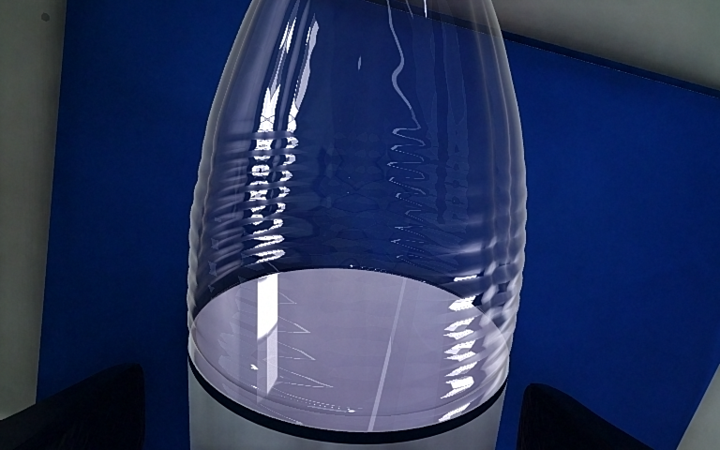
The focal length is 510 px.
- left-right and up-down from the tool axis to pixel (92, 342): 66 mm to the left, 9 mm up
- end effector approach offset of pixel (660, 204): 21 mm
- EE vertical move in image to aim at pixel (660, 204): up
- pixel (92, 342) approach depth from fingertips: 18 mm
- claw tip to pixel (574, 48) distance: 109 mm
- pixel (660, 204) left/right of gripper: right
